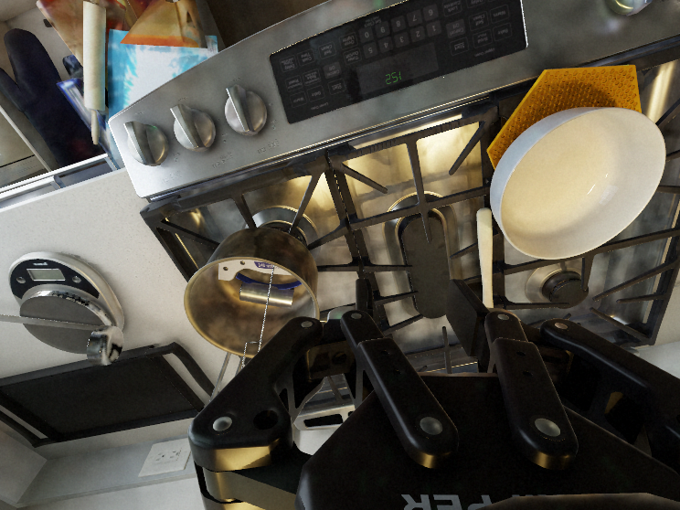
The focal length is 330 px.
- Where along the depth axis is the gray drawer seen at (57,184), counting from the camera? Answer in meters.
= 0.565
- Where along the depth axis is the white bowl seen at (569,160), counting from the camera? Answer in meters.
= 0.411
- Where along the depth axis is the dark oven mitt seen at (36,88), counting from the camera? Answer in meters.
= 0.964
- Where along the depth axis is the surface at (458,249), counting from the camera? Answer in meters.
= 0.585
- Where along the depth axis is the surface at (40,79), counting from the camera? Answer in meters.
= 0.956
- Where along the depth axis is the surface at (47,457), counting from the camera? Answer in meters.
= 0.889
